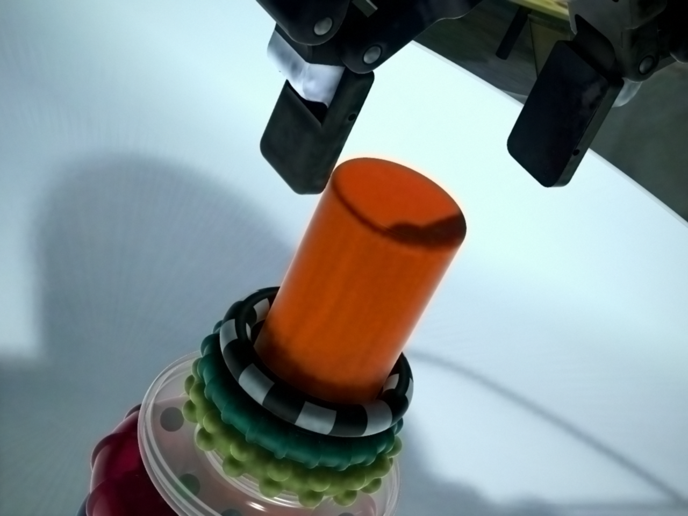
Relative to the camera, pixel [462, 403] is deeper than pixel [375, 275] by 29 centimetres.
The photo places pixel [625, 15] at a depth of 41 centimetres.
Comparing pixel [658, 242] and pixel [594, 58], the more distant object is pixel [658, 242].
